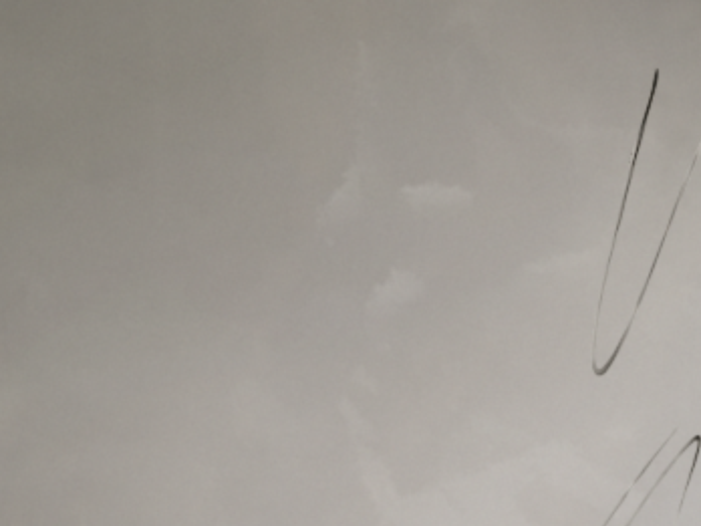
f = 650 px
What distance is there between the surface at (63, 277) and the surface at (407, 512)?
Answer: About 125 mm
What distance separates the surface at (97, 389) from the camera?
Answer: About 149 mm
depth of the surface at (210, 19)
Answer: About 146 mm
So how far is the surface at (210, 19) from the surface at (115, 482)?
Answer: About 118 mm
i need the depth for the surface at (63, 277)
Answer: About 141 mm
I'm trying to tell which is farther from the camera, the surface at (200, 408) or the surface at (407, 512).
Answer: The surface at (407, 512)
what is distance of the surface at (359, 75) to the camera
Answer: About 165 mm
